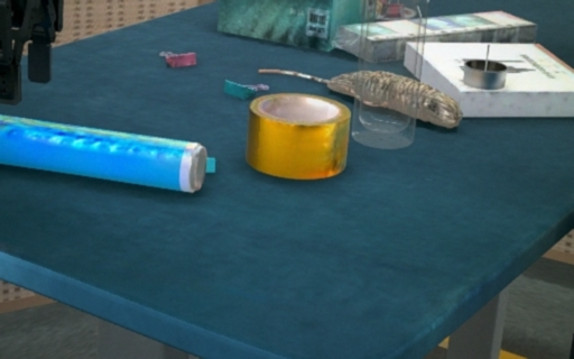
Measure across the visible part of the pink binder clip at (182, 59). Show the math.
Real size ≈ 3.7 cm
Opposite edges: (165, 59), (196, 59)
Apparent size = 196 - 165 = 31 px
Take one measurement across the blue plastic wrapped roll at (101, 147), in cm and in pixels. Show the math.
Real size ≈ 4.5 cm
Opposite edges: (98, 178), (104, 130)
Apparent size = sqrt((104 - 98)^2 + (178 - 130)^2) = 48 px
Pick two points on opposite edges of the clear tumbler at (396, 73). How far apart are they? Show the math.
Real size ≈ 6.5 cm
Opposite edges: (357, 69), (420, 76)
Apparent size = sqrt((420 - 357)^2 + (76 - 69)^2) = 63 px
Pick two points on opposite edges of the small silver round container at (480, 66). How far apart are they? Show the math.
Real size ≈ 5.0 cm
Opposite edges: (464, 65), (507, 69)
Apparent size = sqrt((507 - 464)^2 + (69 - 65)^2) = 43 px
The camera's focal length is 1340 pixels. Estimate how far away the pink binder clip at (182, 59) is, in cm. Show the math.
Depth = focal length * real size / apparent size = 1340 * 3.7 / 31 = 159.9 cm
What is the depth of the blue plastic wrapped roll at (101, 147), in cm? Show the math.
Depth = focal length * real size / apparent size = 1340 * 4.5 / 48 = 125.6 cm
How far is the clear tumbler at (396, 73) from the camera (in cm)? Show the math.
Depth = focal length * real size / apparent size = 1340 * 6.5 / 63 = 138.3 cm
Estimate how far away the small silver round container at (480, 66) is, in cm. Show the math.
Depth = focal length * real size / apparent size = 1340 * 5.0 / 43 = 155.8 cm
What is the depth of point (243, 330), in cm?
99.2
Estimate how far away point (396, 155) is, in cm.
137.9
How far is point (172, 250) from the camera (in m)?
1.117
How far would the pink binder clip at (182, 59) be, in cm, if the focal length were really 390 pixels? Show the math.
Depth = focal length * real size / apparent size = 390 * 3.7 / 31 = 46.5 cm
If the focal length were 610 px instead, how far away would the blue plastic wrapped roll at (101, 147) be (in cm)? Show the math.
Depth = focal length * real size / apparent size = 610 * 4.5 / 48 = 57.2 cm
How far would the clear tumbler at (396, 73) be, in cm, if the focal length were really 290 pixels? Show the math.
Depth = focal length * real size / apparent size = 290 * 6.5 / 63 = 29.9 cm
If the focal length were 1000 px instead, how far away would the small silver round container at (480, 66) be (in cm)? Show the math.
Depth = focal length * real size / apparent size = 1000 * 5.0 / 43 = 116.3 cm
